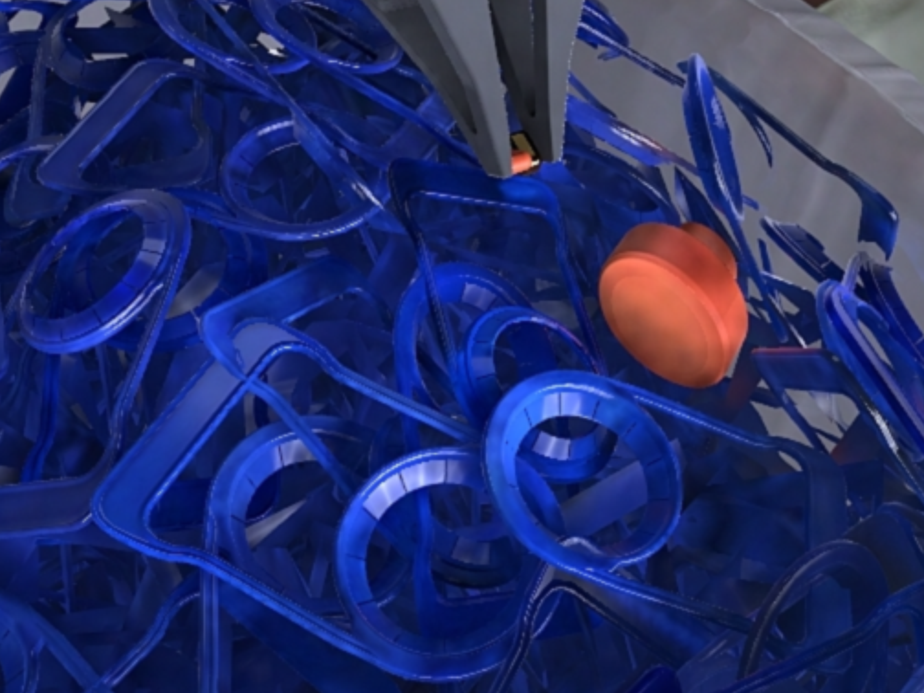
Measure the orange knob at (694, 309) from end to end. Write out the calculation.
True size ≈ 5.4 cm
Endpoints: (610, 253), (742, 340)
Size in the image = √((742 - 610)² + (340 - 253)²) = 158 px
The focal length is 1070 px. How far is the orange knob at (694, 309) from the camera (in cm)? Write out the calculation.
Distance = focal length · true size / size in the image = 1070 · 5.4 / 158 = 36.6 cm
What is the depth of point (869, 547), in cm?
32.3
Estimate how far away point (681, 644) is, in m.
0.296
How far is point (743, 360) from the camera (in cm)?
44.1
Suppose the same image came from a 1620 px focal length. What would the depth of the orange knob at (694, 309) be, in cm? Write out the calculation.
Distance = focal length · true size / size in the image = 1620 · 5.4 / 158 = 55.4 cm
